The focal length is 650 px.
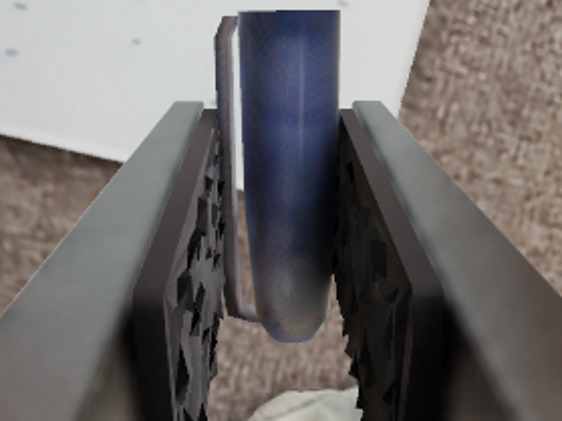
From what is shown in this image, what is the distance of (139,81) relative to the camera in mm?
160

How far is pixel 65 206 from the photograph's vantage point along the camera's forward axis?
0.167m

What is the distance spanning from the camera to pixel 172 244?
0.047 metres

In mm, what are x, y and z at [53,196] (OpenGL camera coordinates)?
(-57, 3, -166)

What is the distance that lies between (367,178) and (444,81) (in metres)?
0.124

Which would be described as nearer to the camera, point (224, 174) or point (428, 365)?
point (428, 365)

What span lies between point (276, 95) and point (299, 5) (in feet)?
0.302

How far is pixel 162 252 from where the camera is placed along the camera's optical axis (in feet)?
0.151

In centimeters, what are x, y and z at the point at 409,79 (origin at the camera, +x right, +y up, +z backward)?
(3.4, 3.4, -17.4)

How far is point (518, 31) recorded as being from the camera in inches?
6.94

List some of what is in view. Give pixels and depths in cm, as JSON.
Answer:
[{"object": "blue marker cap", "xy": [307, 53], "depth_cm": 7.6}]

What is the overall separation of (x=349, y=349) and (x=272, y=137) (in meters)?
0.027

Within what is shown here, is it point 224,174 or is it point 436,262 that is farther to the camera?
point 224,174

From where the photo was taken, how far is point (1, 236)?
16.6 centimetres

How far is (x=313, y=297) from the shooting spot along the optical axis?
0.086 meters

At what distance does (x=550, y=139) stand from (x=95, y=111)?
0.399 ft

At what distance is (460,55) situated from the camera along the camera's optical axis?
17.5 centimetres
